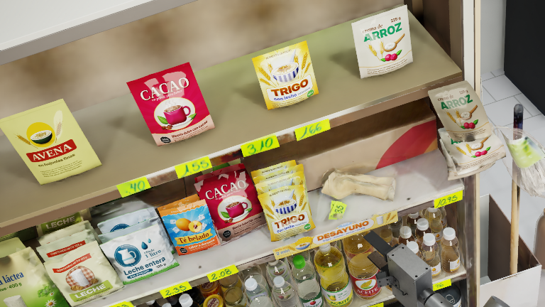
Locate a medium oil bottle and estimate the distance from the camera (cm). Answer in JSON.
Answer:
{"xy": [342, 287], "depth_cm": 149.3}

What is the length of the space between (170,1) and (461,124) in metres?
0.596

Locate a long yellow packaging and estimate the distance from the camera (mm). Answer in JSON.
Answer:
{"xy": [296, 247], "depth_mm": 1335}

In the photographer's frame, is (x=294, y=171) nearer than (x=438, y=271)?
Yes

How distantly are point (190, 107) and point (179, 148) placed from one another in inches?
3.55

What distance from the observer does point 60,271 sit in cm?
129.0

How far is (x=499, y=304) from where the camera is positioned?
104.2 cm

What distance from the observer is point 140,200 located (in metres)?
1.393

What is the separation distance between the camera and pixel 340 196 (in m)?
1.380

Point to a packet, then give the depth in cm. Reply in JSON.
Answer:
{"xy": [287, 82], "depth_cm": 111.3}

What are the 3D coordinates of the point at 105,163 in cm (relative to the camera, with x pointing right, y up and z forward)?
(-33.8, -2.1, 116.5)

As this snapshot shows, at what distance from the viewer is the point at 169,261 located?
4.416 ft

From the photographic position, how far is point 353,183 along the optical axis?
1.379 metres

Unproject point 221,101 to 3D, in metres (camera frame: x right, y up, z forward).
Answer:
(-0.109, 0.111, 1.227)

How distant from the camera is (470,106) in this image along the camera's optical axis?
1099 mm

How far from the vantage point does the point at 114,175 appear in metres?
1.132

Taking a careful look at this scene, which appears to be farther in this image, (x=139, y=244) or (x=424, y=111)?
(x=424, y=111)

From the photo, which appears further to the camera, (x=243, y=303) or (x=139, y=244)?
(x=243, y=303)

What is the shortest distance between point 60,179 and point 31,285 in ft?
0.982

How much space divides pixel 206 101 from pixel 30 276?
0.551m
